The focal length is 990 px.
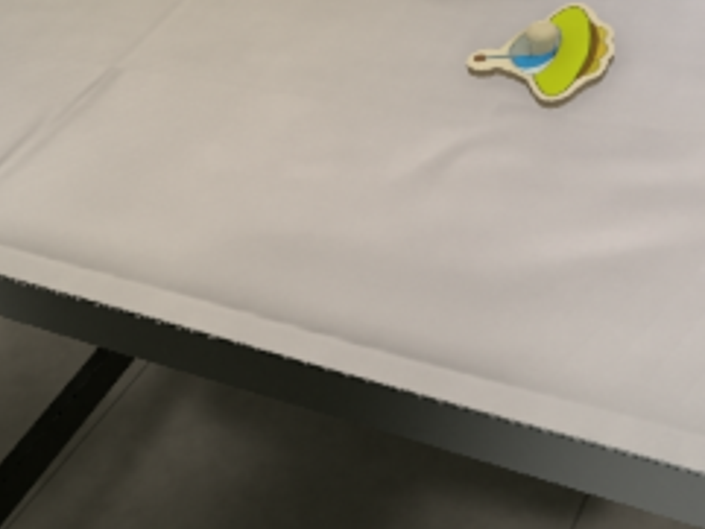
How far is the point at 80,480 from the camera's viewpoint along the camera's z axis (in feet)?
3.97

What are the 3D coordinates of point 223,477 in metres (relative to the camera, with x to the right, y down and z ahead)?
(-0.150, 0.252, 1.176)

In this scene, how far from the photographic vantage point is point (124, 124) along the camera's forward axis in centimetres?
39.6

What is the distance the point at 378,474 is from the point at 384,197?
84.5cm

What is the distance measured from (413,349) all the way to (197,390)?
3.370ft

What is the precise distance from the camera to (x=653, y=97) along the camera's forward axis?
0.35 meters

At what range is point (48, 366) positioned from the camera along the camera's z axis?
1358 mm

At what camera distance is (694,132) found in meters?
0.34

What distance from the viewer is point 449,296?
0.984 ft

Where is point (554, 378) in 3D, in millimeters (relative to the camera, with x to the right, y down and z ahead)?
(56, 32, 270)

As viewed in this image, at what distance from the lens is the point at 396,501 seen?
1110 mm

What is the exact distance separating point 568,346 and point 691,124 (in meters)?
0.11

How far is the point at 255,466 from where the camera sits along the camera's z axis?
3.872ft

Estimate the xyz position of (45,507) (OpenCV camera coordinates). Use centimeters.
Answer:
(-35.9, 28.6, 119.2)

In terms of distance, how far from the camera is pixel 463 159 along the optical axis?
34.6cm
